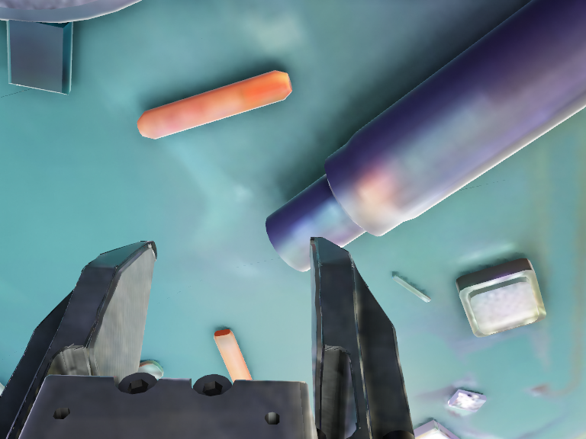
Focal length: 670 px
how far do I still have to push forward to be even with the orange rod at [217, 100]
(1) 3.4 inches
(2) 6.8 inches
(3) 1.7 inches
Answer:
3
how far do I still have to push forward to be even with pixel [180, 207]
(1) 2.2 inches
(2) 4.0 inches
(3) 0.7 inches
(4) 1.2 inches
Answer:
1
how far do I still have to push forward to be even with the small rounded square block at [504, 291]
(1) 2.1 inches
(2) 1.3 inches
(3) 5.6 inches
(4) 3.4 inches
Answer:
1
